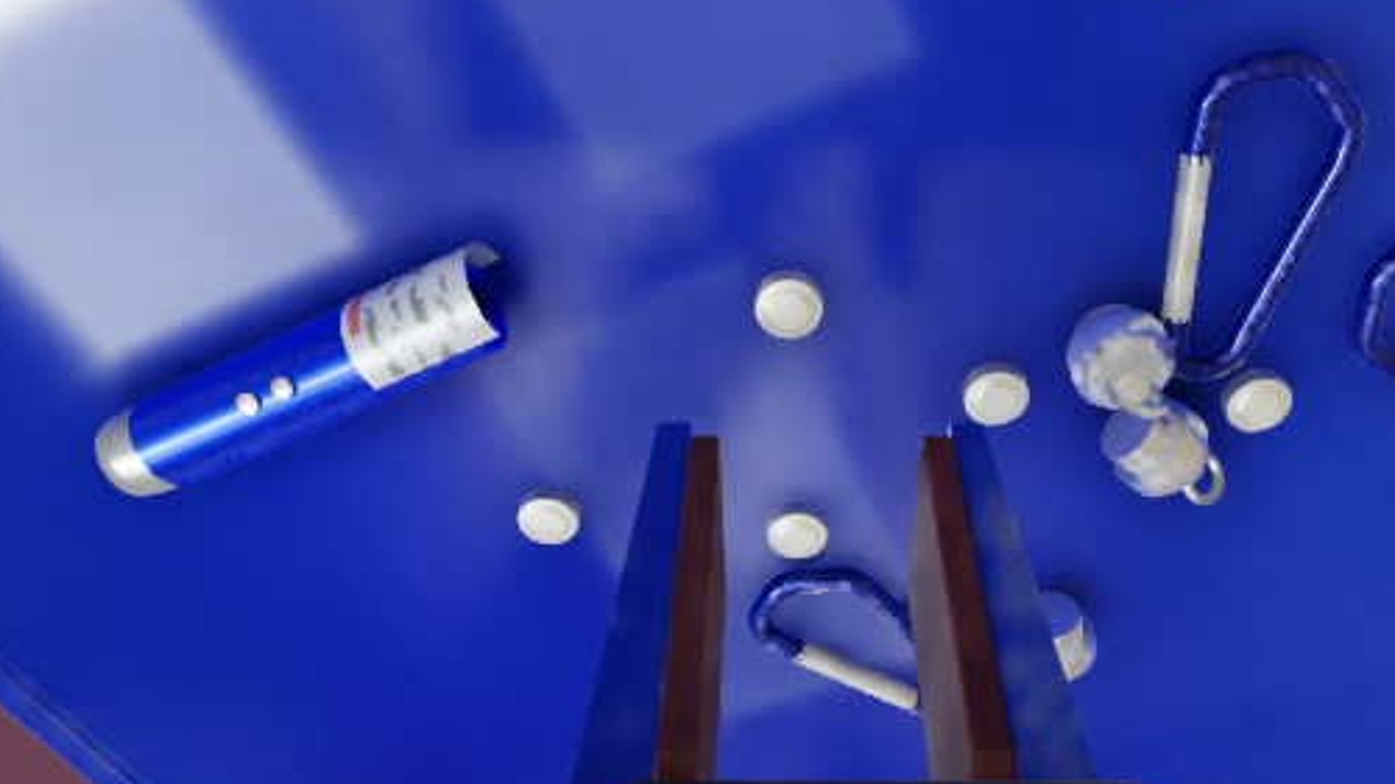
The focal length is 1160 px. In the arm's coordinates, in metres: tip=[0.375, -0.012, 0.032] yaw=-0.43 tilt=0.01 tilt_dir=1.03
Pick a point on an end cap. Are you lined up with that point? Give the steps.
End cap: pixel (1103, 361)
Going straight down, the gripper lands at: (811, 341)
Offset right in the image ≈ 0.037 m
Offset up in the image ≈ 0.004 m
Image right, in the arm's axes = (cos(yaw), sin(yaw)) = (cos(-0.43), sin(-0.43)) = (0.909, -0.417)
Image up, in the arm's axes = (-sin(yaw), cos(yaw)) = (0.417, 0.909)
Move = offset right * image right + offset up * image up = 0.037 * (0.909, -0.417) + 0.004 * (0.417, 0.909) = (0.035, -0.012) m
Target = tip + move = (0.375, -0.012) + (0.035, -0.012) = (0.410, -0.024) m
Length of the move = sqrt(0.035^2 + (-0.012)^2) = 0.037 m
Lined up (within 0.02 m)? 0.037 >= 0.02, so no
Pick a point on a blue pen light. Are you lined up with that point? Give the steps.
Blue pen light: pixel (163, 453)
Going straight down, the gripper lands at: (811, 341)
Offset right in the image ≈ -0.086 m
Offset up in the image ≈ -0.010 m
Image right, in the arm's axes = (cos(yaw), sin(yaw)) = (cos(-0.43), sin(-0.43)) = (0.909, -0.417)
Image up, in the arm's axes = (-sin(yaw), cos(yaw)) = (0.417, 0.909)
Move = offset right * image right + offset up * image up = -0.086 * (0.909, -0.417) + (-0.010) * (0.417, 0.909) = (-0.082, 0.027) m
Target = tip + move = (0.375, -0.012) + (-0.082, 0.027) = (0.293, 0.015) m
Length of the move = sqrt((-0.082)^2 + 0.027^2) = 0.086 m
Lined up (within 0.02 m)? 0.086 >= 0.02, so no
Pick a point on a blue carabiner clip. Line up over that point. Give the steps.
Blue carabiner clip: pixel (1379, 355)
Going straight down, the gripper lands at: (811, 341)
Offset right in the image ≈ 0.076 m
Offset up in the image ≈ 0.001 m
Image right, in the arm's axes = (cos(yaw), sin(yaw)) = (cos(-0.43), sin(-0.43)) = (0.909, -0.417)
Image up, in the arm's axes = (-sin(yaw), cos(yaw)) = (0.417, 0.909)
Move = offset right * image right + offset up * image up = 0.076 * (0.909, -0.417) + 0.001 * (0.417, 0.909) = (0.070, -0.031) m
Target = tip + move = (0.375, -0.012) + (0.070, -0.031) = (0.445, -0.043) m
Length of the move = sqrt(0.070^2 + (-0.031)^2) = 0.077 m
Lined up already (within 0.02 m)? 0.077 >= 0.02, so no
